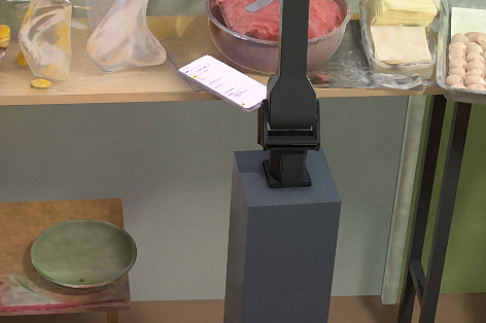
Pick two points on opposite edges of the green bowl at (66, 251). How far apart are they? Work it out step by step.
True size ≈ 18.7 cm
Opposite edges: (30, 255), (136, 255)
Size in pixels = 136 - 30 = 106 px
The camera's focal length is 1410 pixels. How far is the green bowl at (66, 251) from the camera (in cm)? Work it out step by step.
Depth = focal length × true size / size in pixels = 1410 × 18.7 / 106 = 248.7 cm
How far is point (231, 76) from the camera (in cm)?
233.7
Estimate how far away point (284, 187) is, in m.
2.103
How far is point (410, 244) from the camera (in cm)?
282.3
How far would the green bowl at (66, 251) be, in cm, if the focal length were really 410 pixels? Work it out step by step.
Depth = focal length × true size / size in pixels = 410 × 18.7 / 106 = 72.3 cm
